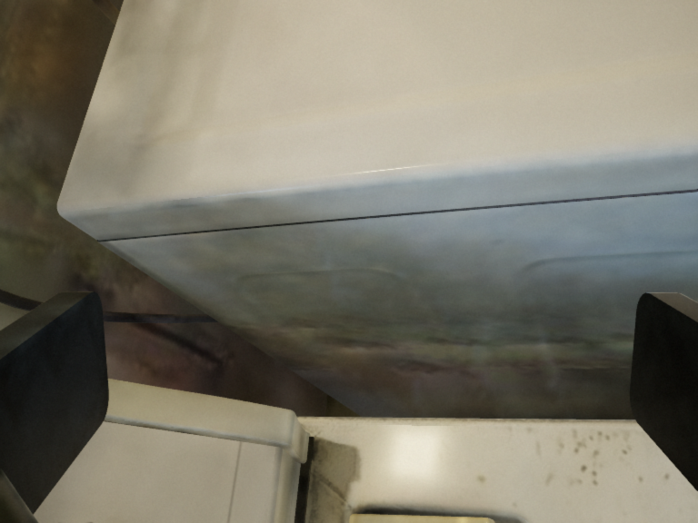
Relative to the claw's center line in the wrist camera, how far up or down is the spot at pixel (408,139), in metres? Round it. 0.02 up
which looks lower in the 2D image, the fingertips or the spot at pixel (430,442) the spot at pixel (430,442)
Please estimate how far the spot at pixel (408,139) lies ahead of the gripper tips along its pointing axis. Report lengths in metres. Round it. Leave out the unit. 0.22
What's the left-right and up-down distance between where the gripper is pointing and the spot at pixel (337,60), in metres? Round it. 0.01 to the left, then 0.06 up
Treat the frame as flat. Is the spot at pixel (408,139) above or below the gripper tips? above
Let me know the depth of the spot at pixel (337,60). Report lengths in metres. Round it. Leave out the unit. 0.37
